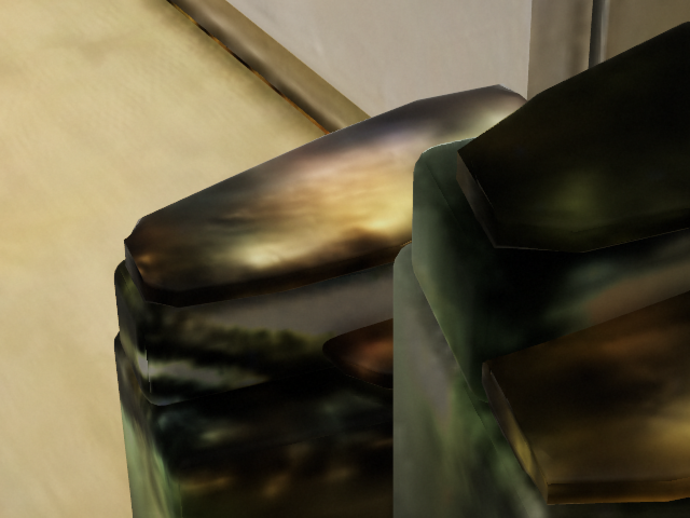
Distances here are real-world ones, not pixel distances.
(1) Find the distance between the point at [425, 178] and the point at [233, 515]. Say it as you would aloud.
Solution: One hundred twenty-six millimetres
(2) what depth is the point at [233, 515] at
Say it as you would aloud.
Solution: Three hundred forty-five millimetres
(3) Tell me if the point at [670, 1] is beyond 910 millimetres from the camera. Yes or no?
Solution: No
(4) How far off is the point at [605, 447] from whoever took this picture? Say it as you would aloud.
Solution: Two hundred two millimetres
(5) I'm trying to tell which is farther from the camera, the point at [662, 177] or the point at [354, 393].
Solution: The point at [354, 393]
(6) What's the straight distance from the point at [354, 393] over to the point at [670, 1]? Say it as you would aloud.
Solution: One hundred eighty-seven millimetres
